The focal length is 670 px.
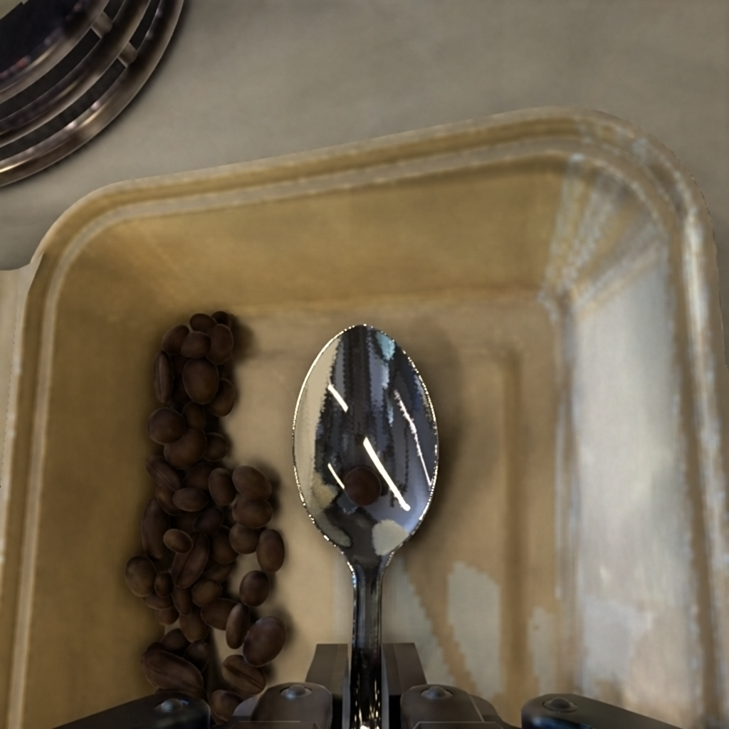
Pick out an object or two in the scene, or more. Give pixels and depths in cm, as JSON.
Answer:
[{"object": "round metallic rack", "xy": [33, 48], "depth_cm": 18.5}, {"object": "silver spoon", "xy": [354, 400], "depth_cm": 16.1}, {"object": "coffee bean", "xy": [205, 587], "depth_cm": 17.6}]

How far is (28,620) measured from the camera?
15.7 centimetres

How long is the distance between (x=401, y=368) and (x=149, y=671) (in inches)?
4.16

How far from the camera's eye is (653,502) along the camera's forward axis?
0.401 ft

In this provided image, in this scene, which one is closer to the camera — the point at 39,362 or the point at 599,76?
the point at 39,362

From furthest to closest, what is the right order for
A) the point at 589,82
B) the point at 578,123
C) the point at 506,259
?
the point at 589,82, the point at 506,259, the point at 578,123

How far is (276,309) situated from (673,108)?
0.139 metres

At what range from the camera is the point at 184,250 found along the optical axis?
17.2cm

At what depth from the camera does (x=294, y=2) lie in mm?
216

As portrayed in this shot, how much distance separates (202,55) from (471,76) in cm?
8.6

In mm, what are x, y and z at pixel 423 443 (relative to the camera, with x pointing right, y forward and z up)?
(14, 160, -19)

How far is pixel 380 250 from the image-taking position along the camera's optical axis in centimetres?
16.1

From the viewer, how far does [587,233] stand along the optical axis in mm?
140

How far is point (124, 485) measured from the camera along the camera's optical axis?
0.590ft

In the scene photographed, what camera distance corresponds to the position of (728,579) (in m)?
0.105

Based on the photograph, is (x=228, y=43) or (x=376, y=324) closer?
(x=376, y=324)

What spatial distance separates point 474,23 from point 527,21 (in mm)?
17

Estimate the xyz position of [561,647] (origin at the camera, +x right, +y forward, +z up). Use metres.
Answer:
(0.045, 0.153, -0.065)
